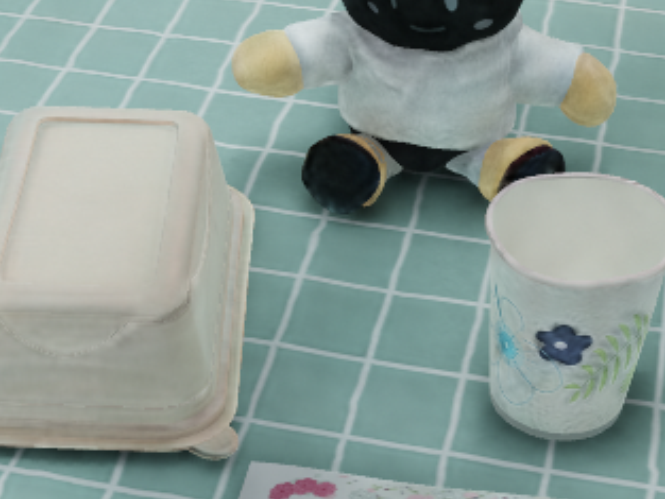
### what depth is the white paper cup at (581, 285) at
approx. 580 mm

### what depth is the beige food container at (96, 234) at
approx. 645 mm

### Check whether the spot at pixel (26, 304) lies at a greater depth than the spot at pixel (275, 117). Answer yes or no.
no

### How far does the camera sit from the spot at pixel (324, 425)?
approx. 639 mm

